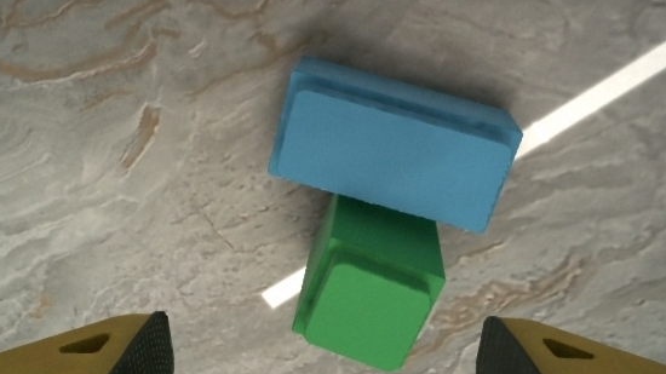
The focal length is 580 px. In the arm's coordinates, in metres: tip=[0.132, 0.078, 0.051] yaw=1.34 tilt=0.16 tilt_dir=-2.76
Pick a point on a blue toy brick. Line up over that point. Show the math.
Blue toy brick: at (321, 109)
Where the gripper would land: (349, 174)
Error right in the picture ≈ -0.008 m
Error up in the picture ≈ 0.018 m
Picture right, in the arm's axes = (cos(yaw), sin(yaw)) = (cos(1.34), sin(1.34)) = (0.229, 0.973)
Picture up, in the arm's axes = (-sin(yaw), cos(yaw)) = (-0.973, 0.229)
Move = error right × picture right + error up × picture up = -0.008 × (0.229, 0.973) + 0.018 × (-0.973, 0.229) = (-0.019, -0.004) m
Target = tip + move = (0.132, 0.078) + (-0.019, -0.004) = (0.113, 0.074) m
Distance to move = √((-0.019)² + (-0.004)²) = 0.019 m
Lined up already (within 0.02 m)? 0.019 < 0.02, so yes
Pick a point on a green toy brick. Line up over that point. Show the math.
Green toy brick: at (392, 255)
Where the gripper would land: (349, 174)
Error right in the picture ≈ 0.012 m
Error up in the picture ≈ -0.017 m
Picture right, in the arm's axes = (cos(yaw), sin(yaw)) = (cos(1.34), sin(1.34)) = (0.229, 0.973)
Picture up, in the arm's axes = (-sin(yaw), cos(yaw)) = (-0.973, 0.229)
Move = error right × picture right + error up × picture up = 0.012 × (0.229, 0.973) + (-0.017) × (-0.973, 0.229) = (0.019, 0.008) m
Target = tip + move = (0.132, 0.078) + (0.019, 0.008) = (0.151, 0.086) m
Distance to move = √(0.019² + 0.008²) = 0.021 m
Lined up already (within 0.02 m)? 0.021 ≥ 0.02, so no
